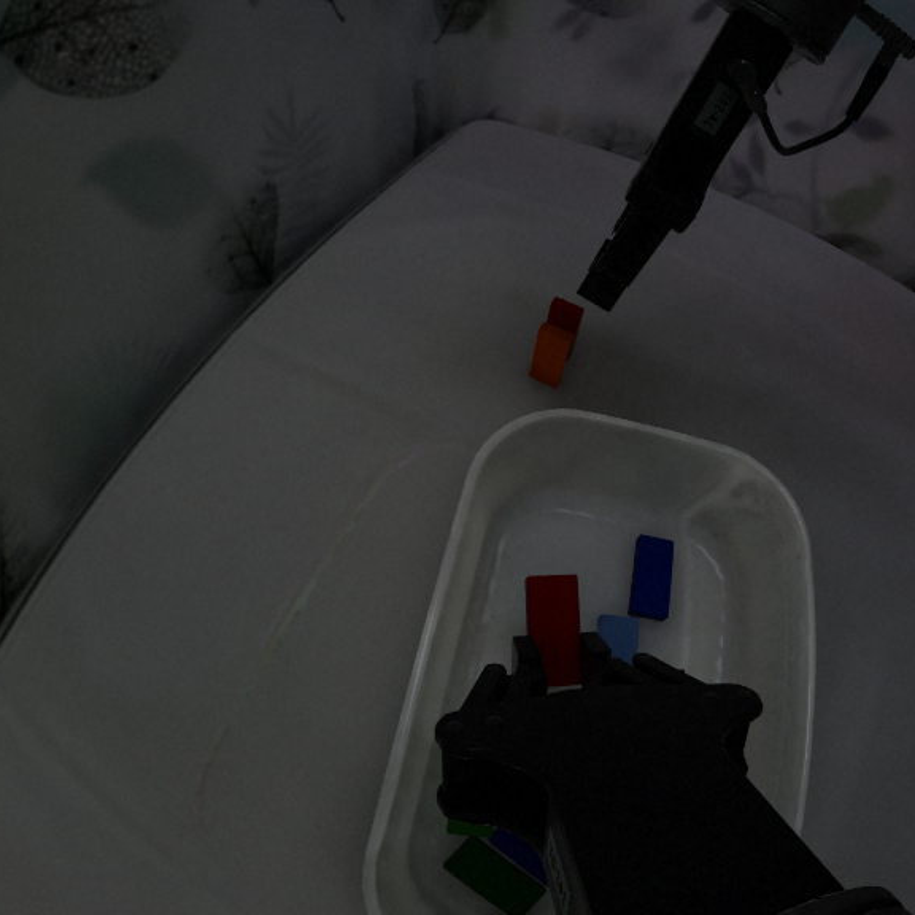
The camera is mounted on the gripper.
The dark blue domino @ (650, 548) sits 25.9 cm from the camera.
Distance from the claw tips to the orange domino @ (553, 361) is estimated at 17.6 cm.
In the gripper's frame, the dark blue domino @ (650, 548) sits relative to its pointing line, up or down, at 2.4 cm up.
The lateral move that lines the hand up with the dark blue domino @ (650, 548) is 6.5 cm to the right.
